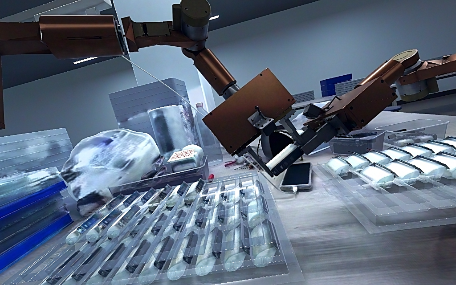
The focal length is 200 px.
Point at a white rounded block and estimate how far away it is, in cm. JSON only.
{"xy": [282, 162], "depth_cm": 35.2}
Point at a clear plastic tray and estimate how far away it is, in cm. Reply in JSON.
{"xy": [397, 195], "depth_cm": 40.9}
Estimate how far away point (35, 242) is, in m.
0.537
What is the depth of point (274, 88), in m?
0.360
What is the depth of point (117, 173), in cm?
68.8
